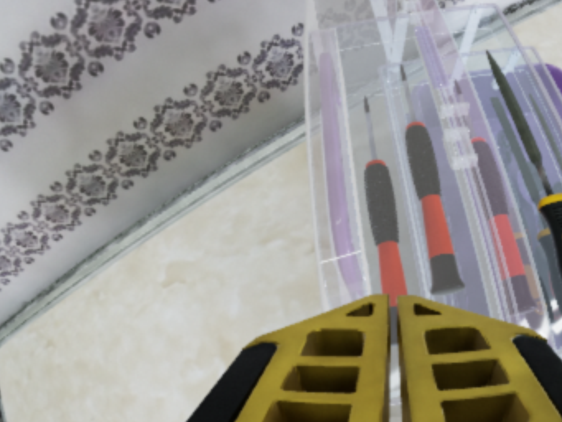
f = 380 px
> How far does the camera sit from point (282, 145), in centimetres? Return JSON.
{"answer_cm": 43.4}
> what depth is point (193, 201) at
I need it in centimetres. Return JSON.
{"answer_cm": 44.3}
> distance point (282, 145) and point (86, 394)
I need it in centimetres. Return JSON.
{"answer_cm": 36.9}
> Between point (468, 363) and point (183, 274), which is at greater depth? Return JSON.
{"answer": "point (183, 274)"}
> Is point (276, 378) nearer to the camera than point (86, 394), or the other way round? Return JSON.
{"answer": "point (276, 378)"}
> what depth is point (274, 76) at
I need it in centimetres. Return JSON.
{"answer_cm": 38.0}
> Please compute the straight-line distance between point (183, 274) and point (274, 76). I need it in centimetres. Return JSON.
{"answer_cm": 22.2}
